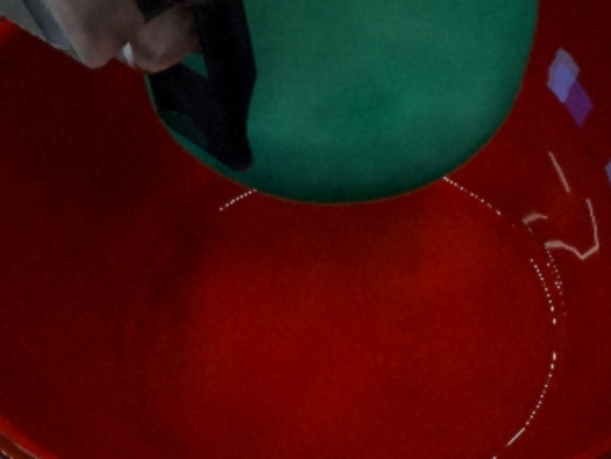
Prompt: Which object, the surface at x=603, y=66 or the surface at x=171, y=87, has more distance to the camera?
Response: The surface at x=603, y=66.

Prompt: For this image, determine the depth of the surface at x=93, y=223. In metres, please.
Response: 0.311m.

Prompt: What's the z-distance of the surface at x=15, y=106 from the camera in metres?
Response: 0.299m.

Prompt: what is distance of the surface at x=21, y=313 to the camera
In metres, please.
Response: 0.286m.

